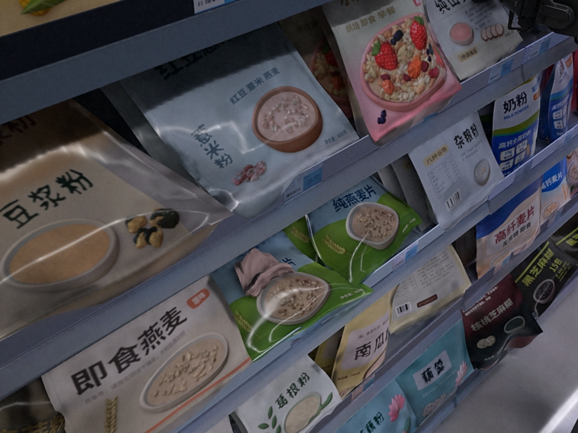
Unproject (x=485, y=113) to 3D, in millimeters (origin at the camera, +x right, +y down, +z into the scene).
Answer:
(430, -227, 1442)

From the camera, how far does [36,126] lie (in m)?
0.73

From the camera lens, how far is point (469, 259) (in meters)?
1.69

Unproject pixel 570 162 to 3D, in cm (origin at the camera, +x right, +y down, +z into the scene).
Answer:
(82.5, -15.8, 192.9)

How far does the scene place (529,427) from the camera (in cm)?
187.9

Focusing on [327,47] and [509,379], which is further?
[509,379]

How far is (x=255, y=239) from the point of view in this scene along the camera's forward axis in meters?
0.88

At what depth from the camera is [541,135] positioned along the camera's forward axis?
1.59m

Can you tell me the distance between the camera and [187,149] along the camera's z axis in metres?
0.80

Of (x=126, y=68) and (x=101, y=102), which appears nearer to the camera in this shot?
(x=126, y=68)

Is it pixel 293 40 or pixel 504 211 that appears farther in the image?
pixel 504 211

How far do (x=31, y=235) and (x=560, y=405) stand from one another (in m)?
1.73

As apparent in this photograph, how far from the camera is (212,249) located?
83.4cm

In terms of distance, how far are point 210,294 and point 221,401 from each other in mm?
181

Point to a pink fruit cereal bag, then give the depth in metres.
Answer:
(384, 53), 0.967 metres

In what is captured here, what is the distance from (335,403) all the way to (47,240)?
0.83 metres

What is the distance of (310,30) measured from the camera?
102.3 cm

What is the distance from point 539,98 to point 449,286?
481mm
